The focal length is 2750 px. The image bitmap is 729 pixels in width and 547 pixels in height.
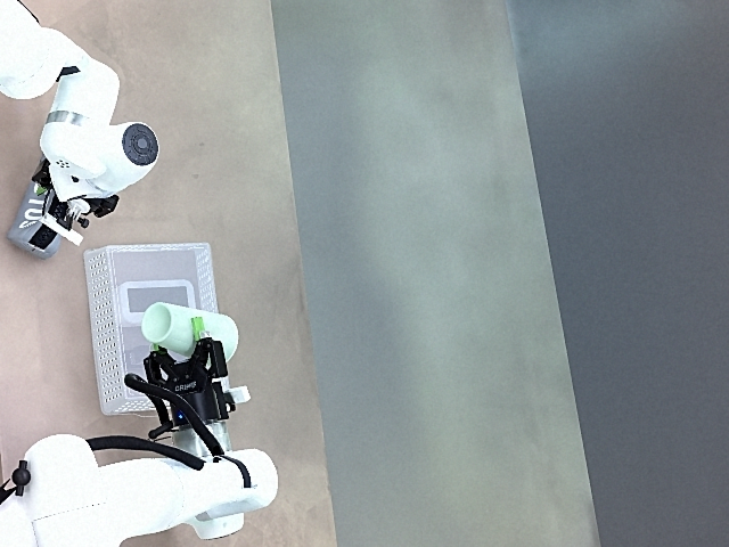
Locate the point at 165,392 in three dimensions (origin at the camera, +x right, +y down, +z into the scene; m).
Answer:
(-0.312, 0.187, 4.319)

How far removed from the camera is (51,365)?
180.50 inches

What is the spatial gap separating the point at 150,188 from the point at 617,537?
71.12 inches

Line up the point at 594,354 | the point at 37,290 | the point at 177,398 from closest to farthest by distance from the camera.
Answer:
the point at 177,398, the point at 37,290, the point at 594,354

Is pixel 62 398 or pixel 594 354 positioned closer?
pixel 62 398

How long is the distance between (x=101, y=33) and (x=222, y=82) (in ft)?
0.782

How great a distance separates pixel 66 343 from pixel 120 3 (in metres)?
0.626

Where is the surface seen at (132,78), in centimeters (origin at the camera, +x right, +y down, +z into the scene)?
(-40.4, -34.0, 478.4)

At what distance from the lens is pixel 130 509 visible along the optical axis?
3945 millimetres

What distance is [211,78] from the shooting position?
485.9 centimetres

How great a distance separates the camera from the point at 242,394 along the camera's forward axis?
175.97 inches

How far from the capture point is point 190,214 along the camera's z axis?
4.776 metres

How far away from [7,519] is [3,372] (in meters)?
0.647

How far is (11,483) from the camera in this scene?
4.502m

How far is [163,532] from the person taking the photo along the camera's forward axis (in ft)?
15.124

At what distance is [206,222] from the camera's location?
4.787m

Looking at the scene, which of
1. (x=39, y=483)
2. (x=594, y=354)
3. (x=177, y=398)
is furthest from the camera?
(x=594, y=354)

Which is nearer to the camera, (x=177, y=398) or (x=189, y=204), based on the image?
(x=177, y=398)

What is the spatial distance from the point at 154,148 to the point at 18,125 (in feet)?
1.359

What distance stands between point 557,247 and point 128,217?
172.2 cm

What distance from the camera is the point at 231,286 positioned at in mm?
4781

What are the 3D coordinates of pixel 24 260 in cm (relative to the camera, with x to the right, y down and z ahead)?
(-57.0, -2.2, 460.6)

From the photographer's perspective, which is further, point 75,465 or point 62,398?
point 62,398
